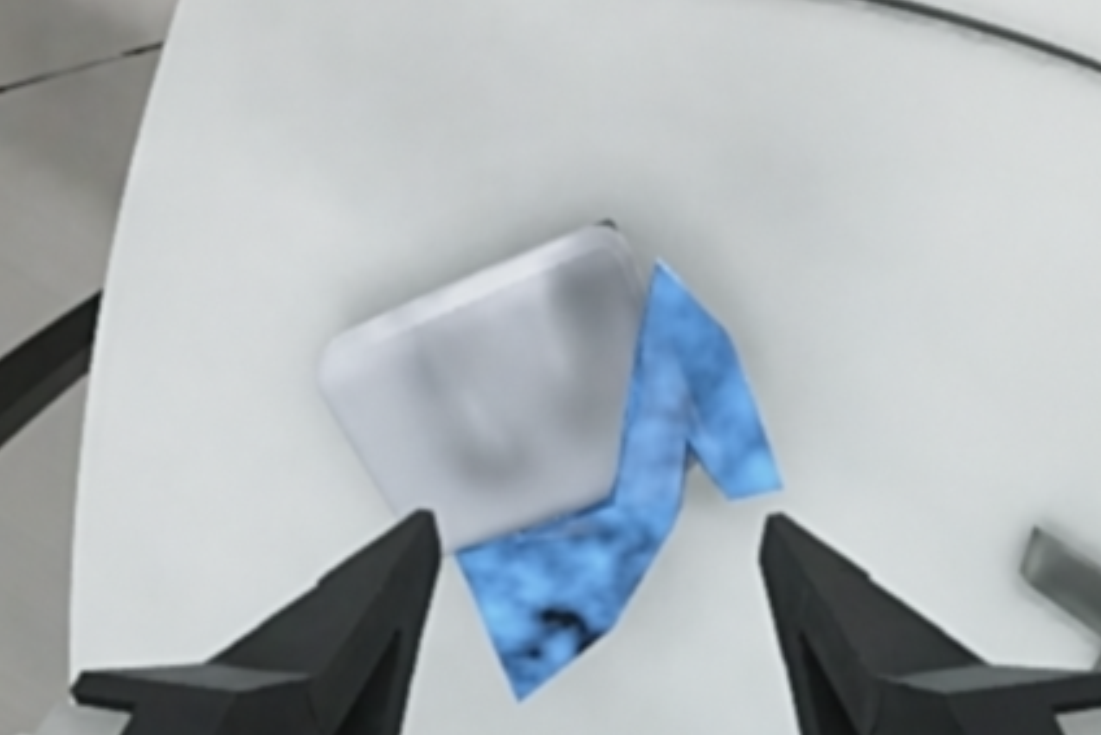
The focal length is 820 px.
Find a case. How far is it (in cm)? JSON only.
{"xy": [580, 437], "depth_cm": 21.6}
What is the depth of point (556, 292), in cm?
19.7
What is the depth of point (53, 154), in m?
0.853
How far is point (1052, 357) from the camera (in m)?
0.243
